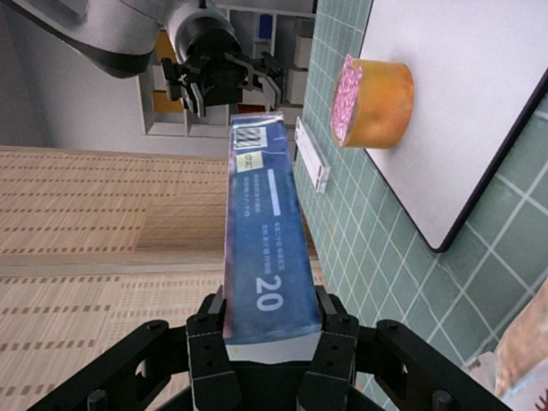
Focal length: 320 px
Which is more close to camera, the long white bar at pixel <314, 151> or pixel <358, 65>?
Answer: pixel <358, 65>
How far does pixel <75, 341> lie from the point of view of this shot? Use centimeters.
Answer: 50.2
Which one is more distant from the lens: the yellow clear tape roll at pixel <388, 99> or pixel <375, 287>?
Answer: pixel <375, 287>
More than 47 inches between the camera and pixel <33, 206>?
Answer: No.
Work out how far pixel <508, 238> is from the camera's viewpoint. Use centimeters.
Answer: 21.9
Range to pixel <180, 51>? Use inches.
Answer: 17.1
